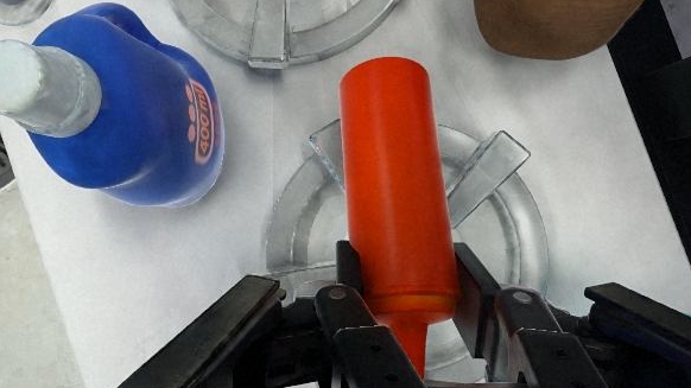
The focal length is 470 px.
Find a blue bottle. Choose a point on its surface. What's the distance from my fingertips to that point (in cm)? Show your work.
Where the fingertips would meet: at (398, 266), depth ≈ 16.7 cm
Blue bottle: at (183, 150), depth ≈ 17.6 cm
Ahead = object depth - fingertip depth = 17.6 - 16.7 = 0.9 cm
Right of the fingertips ≈ -7.8 cm
Down from the fingertips ≈ -4.2 cm
Distance = sqrt(ahead^2 + right^2 + down^2) = sqrt(0.9^2 + (-7.8)^2 + (-4.2)^2) = 8.9 cm
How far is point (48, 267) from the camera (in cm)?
24.9
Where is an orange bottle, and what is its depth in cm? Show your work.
Position in the image: (399, 109)
Edge pixels: (347, 226), (448, 211)
Apparent span = sqrt((448 - 347)^2 + (226 - 211)^2) = 102 px
Actual span ≈ 3.3 cm
Depth = focal length * actual span / apparent span = 470 * 3.3 / 102 = 15.2 cm
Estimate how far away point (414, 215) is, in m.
0.15
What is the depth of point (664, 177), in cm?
56.0
